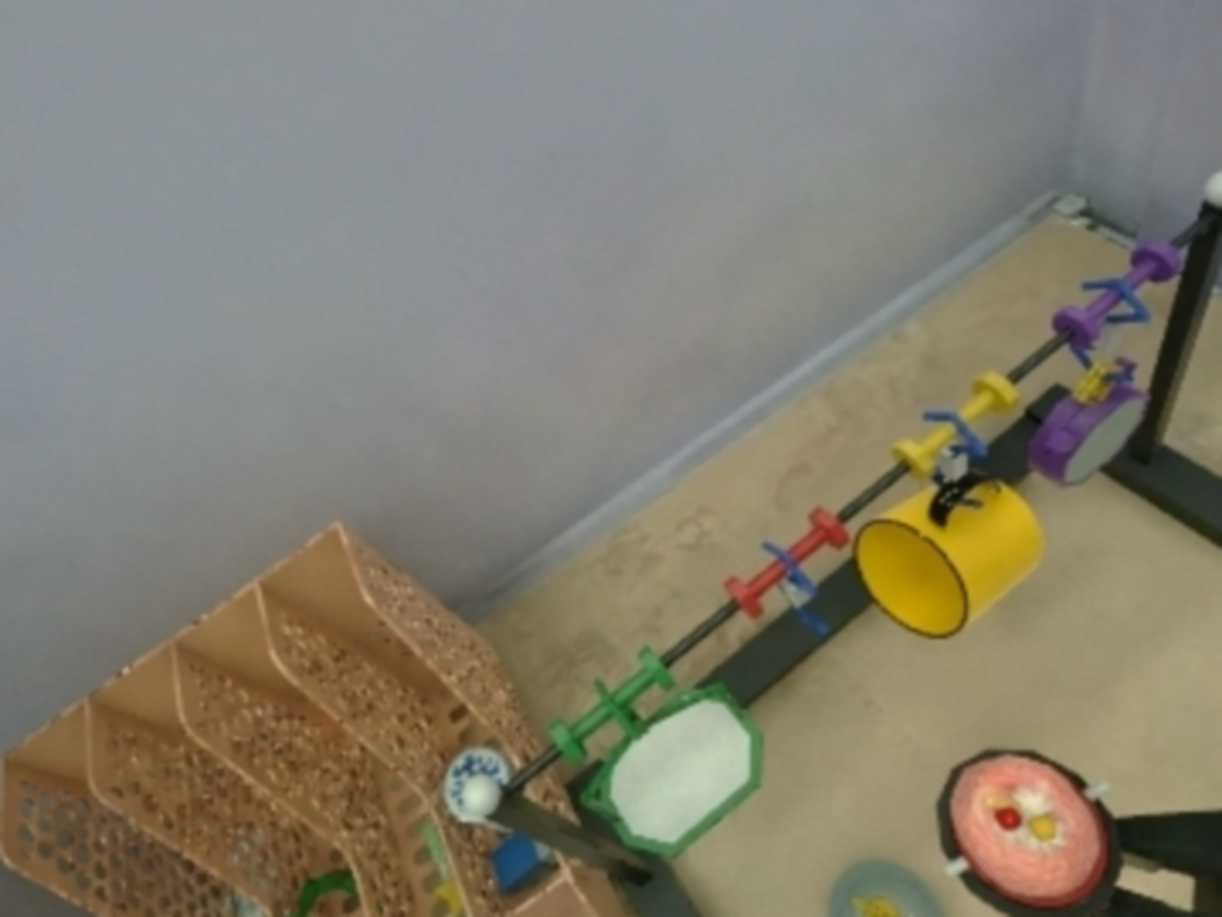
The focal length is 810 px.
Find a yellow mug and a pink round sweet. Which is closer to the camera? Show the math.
Yellow mug: pixel (928, 582), depth ~ 59.3 cm
Pink round sweet: pixel (1020, 820), depth ~ 33.1 cm
Depths: 33.1 < 59.3
Closer: pink round sweet
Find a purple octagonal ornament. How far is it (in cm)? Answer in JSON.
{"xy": [1094, 433], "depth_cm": 54.4}
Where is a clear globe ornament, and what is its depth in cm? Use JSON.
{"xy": [901, 908], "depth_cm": 52.7}
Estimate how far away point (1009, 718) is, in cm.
62.6
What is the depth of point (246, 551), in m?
0.702
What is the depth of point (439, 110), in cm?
54.0
